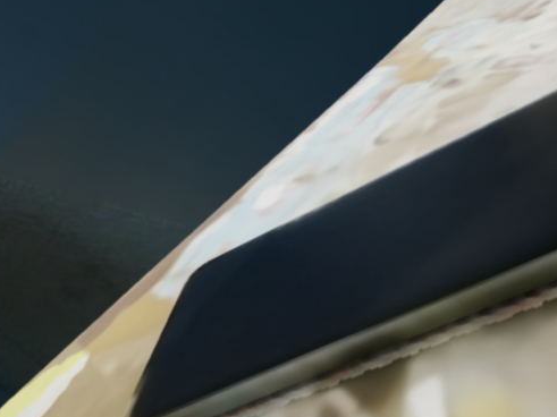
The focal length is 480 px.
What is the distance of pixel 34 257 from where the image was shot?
0.917 m

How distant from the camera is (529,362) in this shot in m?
0.085

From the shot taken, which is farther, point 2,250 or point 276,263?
point 2,250

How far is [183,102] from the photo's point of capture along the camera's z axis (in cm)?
95.4

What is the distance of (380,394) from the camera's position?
102mm

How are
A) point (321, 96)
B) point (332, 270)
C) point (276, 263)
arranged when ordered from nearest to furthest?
point (332, 270) < point (276, 263) < point (321, 96)

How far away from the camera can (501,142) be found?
0.456 ft

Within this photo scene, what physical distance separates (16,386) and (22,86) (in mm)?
519

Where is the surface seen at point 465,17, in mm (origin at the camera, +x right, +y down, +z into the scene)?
(119, -121, 291)

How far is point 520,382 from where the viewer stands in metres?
0.083

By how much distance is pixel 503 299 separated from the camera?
9.8cm

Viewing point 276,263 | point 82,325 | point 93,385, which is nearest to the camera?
point 276,263

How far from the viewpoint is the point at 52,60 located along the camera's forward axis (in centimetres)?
87.6

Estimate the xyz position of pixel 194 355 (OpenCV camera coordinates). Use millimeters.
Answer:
(-23, 44, 149)

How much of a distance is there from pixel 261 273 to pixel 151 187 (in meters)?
0.828

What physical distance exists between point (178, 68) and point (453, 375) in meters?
0.919

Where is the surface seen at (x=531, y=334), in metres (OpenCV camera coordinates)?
(0.051, 0.026, 0.089)

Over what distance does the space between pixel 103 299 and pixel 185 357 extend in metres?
0.874

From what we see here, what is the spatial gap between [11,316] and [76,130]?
0.338 metres

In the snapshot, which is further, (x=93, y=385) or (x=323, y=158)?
(x=323, y=158)

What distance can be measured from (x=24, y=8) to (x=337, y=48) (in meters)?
0.550

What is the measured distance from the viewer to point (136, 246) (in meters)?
0.970

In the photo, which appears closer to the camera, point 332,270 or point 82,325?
point 332,270
